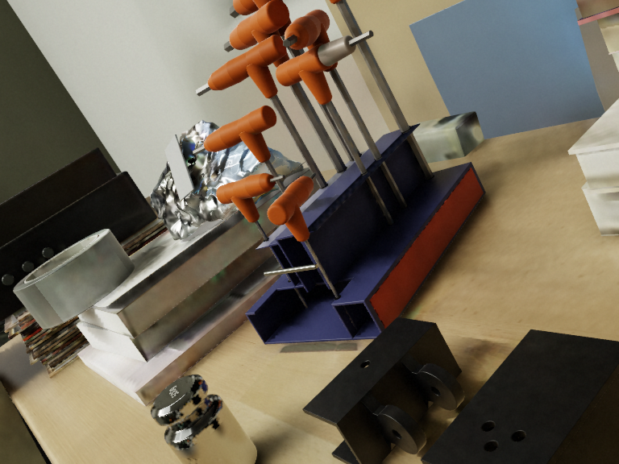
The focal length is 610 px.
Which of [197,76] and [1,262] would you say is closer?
[1,262]

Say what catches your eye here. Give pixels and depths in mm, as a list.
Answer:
- black bracket [393,396]: 302 mm
- hex key [267,24]: 483 mm
- weight [194,426]: 330 mm
- grey tape roll [60,300]: 552 mm

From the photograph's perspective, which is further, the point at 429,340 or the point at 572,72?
the point at 572,72

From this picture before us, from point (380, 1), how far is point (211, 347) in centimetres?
74.1

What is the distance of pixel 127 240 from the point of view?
0.74m

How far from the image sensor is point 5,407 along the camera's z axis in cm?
71.7

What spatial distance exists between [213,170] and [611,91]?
1.836ft

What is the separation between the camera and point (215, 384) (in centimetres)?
46.6

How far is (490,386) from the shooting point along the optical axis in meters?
0.24

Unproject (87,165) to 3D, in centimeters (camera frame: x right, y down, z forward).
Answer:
(-25.6, -7.7, 70.5)

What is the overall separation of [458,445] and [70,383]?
1.743 feet

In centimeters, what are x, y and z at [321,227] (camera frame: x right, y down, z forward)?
(0.9, -0.3, 42.8)

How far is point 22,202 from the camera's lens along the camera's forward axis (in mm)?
675

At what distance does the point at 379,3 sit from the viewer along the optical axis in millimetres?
1046

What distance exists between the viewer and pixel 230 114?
5.621 ft

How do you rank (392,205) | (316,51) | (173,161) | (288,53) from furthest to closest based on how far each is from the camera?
(288,53) > (173,161) > (392,205) > (316,51)

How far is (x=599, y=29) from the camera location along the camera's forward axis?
2.526 feet

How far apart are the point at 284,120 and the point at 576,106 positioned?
1.819ft
